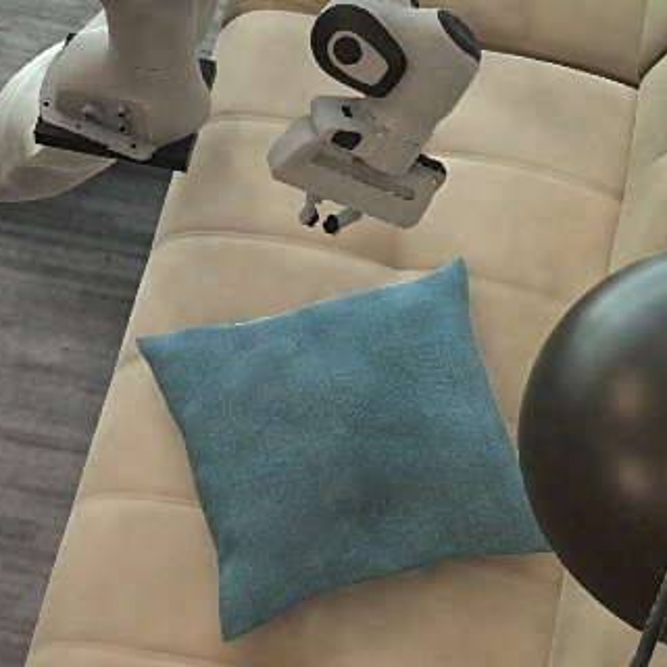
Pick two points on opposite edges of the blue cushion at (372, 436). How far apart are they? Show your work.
Physical span ≈ 37.7 cm
Edge pixels: (193, 487), (497, 402)
Apparent span = √((497 − 193)² + (487 − 402)²) = 316 px
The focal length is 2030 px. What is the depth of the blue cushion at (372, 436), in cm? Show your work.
Depth = focal length × physical span ÷ apparent span = 2030 × 37.7 ÷ 316 = 242.2 cm
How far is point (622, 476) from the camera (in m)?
1.568
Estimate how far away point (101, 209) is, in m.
3.135
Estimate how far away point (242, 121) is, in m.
2.770
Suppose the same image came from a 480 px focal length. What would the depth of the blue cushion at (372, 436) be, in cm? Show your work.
Depth = focal length × physical span ÷ apparent span = 480 × 37.7 ÷ 316 = 57.3 cm
